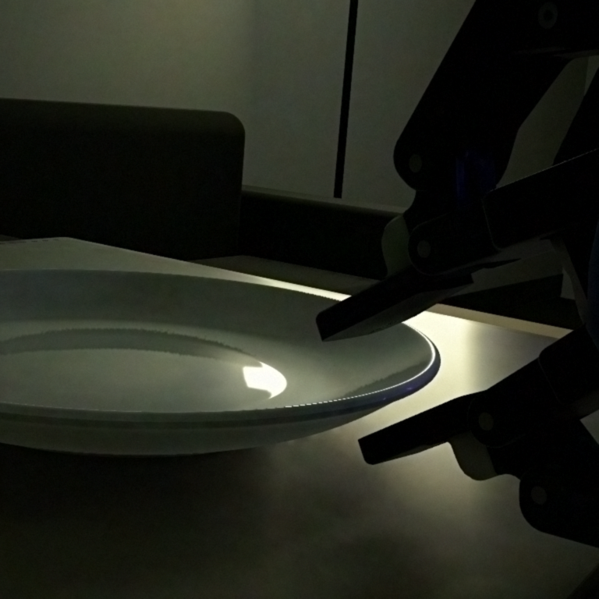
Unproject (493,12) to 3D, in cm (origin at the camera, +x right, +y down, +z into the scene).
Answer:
(4.0, -5.8, 22.6)

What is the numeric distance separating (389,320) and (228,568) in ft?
0.241

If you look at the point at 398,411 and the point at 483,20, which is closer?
the point at 483,20

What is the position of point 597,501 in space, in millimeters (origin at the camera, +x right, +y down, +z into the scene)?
(59, 40, 219)

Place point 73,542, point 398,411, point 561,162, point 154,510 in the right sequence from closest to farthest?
point 561,162
point 73,542
point 154,510
point 398,411

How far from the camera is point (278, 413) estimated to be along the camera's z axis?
0.265 metres

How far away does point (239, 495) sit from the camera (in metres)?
0.283

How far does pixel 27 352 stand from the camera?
14.18 inches

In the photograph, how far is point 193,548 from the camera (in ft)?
0.814

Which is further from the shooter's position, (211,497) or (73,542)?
(211,497)

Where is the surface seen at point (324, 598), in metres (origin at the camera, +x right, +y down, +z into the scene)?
(0.005, 0.062, 0.229)

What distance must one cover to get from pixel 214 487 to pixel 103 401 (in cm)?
4.8

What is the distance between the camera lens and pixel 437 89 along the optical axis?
23.8 cm

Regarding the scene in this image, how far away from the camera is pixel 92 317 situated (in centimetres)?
41.4

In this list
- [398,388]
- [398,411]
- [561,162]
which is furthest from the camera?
[398,411]

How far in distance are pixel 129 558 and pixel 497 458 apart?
0.083 m

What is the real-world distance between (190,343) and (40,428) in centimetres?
13.8

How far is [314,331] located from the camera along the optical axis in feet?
1.319

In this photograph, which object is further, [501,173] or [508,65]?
[501,173]

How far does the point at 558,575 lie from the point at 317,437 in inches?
4.08

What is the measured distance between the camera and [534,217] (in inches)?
8.62

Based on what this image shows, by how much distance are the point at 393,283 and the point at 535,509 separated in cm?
6.1

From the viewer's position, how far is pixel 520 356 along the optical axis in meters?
0.470
